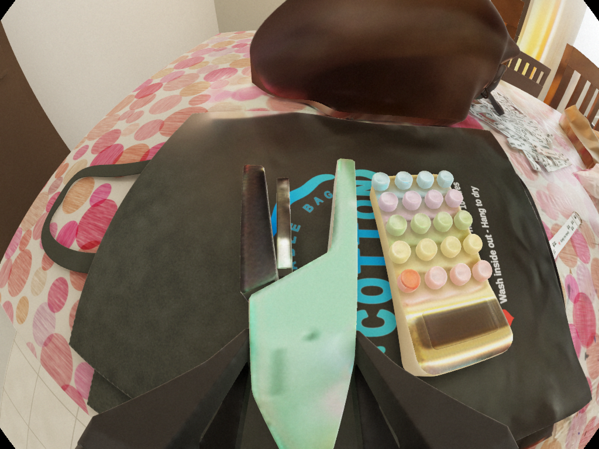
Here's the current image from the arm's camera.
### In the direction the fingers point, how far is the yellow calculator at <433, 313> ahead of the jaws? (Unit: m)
0.023 m

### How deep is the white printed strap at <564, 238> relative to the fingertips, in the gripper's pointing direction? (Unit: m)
0.101 m

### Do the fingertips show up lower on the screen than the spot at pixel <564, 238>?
yes

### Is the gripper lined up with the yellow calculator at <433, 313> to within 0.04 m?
no

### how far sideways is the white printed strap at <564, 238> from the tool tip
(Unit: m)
right 0.330 m

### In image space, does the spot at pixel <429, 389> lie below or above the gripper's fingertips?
below

